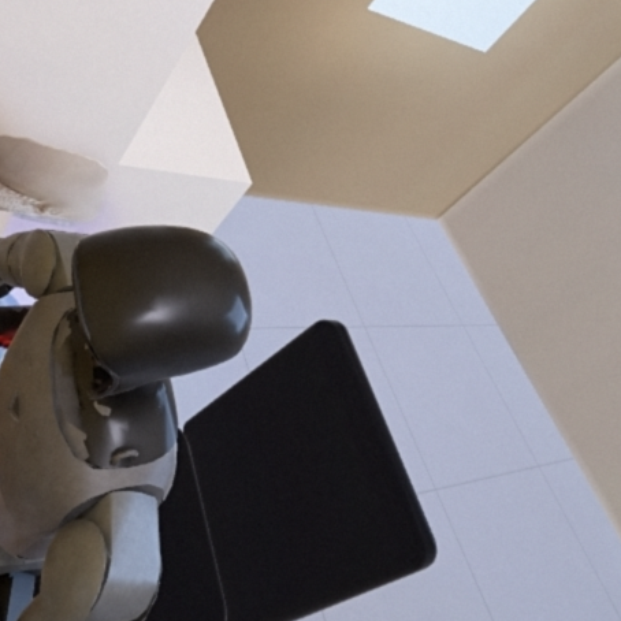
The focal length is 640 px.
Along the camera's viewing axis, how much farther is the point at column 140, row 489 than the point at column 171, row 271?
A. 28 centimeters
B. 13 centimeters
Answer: B
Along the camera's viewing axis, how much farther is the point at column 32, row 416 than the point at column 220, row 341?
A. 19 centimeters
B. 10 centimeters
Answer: B
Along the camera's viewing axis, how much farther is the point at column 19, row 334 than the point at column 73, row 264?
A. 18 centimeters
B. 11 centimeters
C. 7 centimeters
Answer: A
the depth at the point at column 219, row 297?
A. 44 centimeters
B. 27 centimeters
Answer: A
